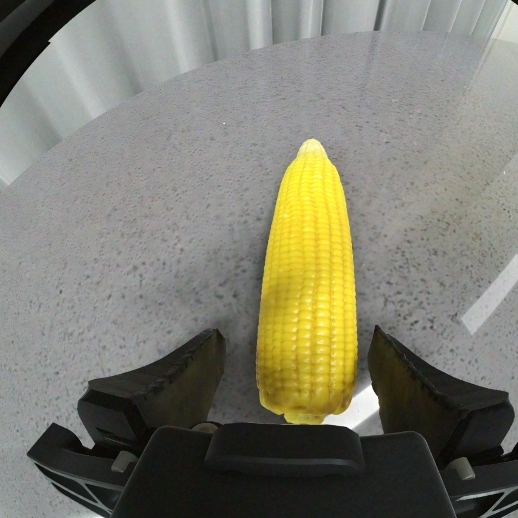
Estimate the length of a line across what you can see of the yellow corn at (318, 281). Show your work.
Physical span ≈ 4.2 cm
Edge pixels: (263, 281), (354, 281)
Span in the image = 354 - 263 = 91 px
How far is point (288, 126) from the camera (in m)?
0.210
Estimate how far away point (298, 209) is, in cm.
13.1
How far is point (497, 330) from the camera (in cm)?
15.1
